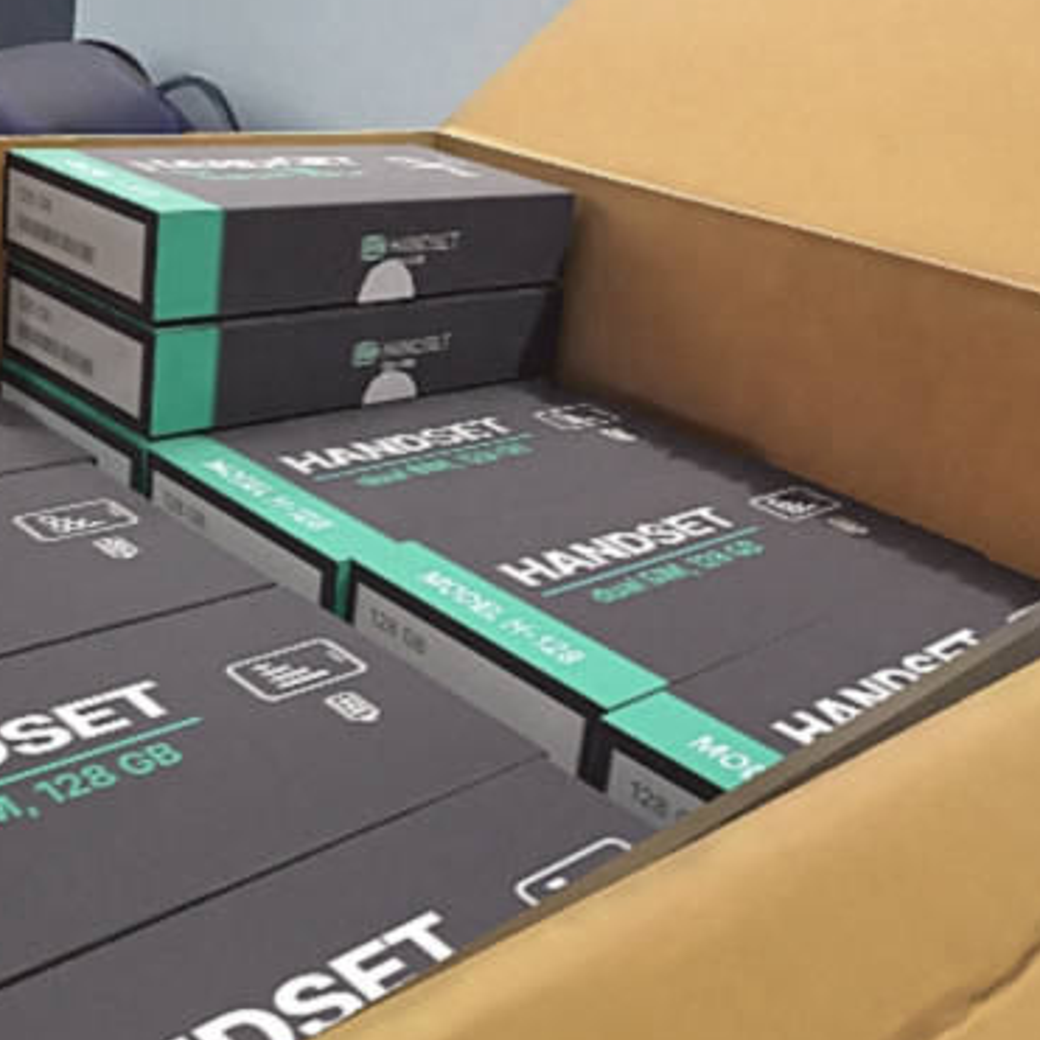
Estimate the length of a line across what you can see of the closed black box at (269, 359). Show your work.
Physical span ≈ 21.6 cm
Edge pixels: (3, 346), (543, 373)
Span in the image = √((543 − 3)² + (373 − 346)²) = 541 px
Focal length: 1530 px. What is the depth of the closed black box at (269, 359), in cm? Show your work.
Depth = focal length × physical span ÷ span in the image = 1530 × 21.6 ÷ 541 = 61.1 cm
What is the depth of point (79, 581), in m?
0.416
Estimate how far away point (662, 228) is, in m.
0.611
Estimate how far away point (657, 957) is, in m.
0.174
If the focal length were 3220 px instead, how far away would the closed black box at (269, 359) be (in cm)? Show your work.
Depth = focal length × physical span ÷ span in the image = 3220 × 21.6 ÷ 541 = 128.6 cm
